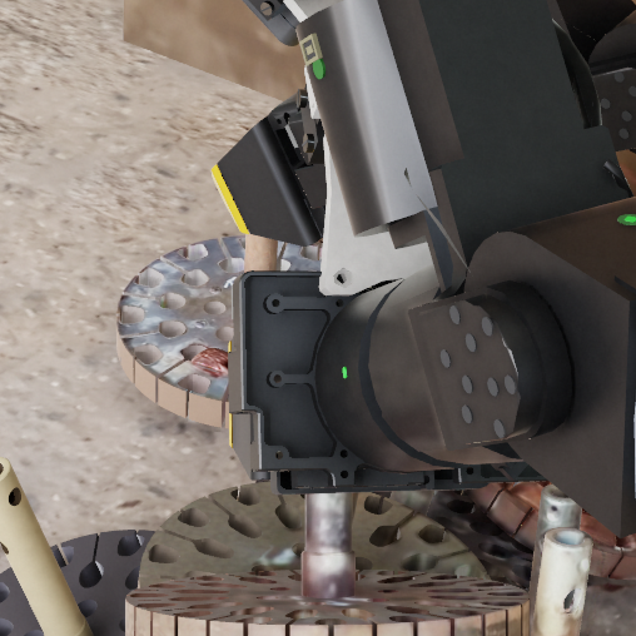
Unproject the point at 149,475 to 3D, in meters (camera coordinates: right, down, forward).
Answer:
(-0.079, 0.073, 0.902)

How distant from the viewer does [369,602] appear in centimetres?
64.2

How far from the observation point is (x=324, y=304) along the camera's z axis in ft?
1.894

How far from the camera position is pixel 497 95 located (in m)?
0.467

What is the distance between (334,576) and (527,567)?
19.9 cm

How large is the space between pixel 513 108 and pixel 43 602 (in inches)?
13.70

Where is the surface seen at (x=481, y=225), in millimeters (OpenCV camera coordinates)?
(40, -22, 460)

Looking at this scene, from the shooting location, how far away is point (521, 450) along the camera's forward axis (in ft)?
1.442

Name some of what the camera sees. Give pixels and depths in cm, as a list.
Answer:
- brown stator (273, 632): 59.6 cm

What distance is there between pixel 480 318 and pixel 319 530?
255mm

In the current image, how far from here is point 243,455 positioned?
619mm

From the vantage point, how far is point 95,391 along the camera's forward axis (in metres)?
0.949

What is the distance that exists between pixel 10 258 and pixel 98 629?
31.3 cm

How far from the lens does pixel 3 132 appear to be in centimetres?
113.5

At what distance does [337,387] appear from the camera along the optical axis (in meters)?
0.553
